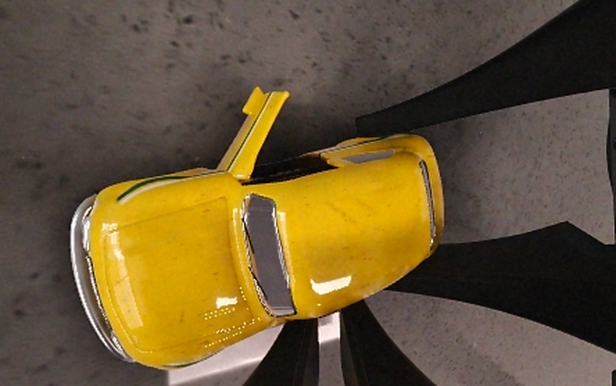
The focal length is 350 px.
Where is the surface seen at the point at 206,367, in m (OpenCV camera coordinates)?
(-0.030, 0.051, 0.106)

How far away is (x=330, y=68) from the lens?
119 millimetres

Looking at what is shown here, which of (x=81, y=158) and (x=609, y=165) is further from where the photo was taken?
(x=609, y=165)

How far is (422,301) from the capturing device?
5.67 inches

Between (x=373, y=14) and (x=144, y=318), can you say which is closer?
(x=144, y=318)

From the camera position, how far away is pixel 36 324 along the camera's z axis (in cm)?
8.7

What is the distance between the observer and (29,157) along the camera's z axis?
85mm

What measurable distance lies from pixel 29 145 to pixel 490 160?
0.166 metres

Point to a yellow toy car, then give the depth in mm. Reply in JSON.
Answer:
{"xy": [354, 225], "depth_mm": 78}

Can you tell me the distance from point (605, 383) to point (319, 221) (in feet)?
0.921

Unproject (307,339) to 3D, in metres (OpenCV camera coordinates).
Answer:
(0.000, 0.035, 0.085)

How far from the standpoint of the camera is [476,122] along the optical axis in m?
0.153

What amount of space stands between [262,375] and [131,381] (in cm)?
4.7

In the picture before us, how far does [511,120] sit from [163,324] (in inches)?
6.63

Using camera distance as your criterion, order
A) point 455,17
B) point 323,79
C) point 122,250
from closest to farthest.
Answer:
point 122,250 → point 323,79 → point 455,17

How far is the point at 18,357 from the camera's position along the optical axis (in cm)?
8.6

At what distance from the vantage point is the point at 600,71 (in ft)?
0.245

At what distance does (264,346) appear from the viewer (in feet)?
0.372
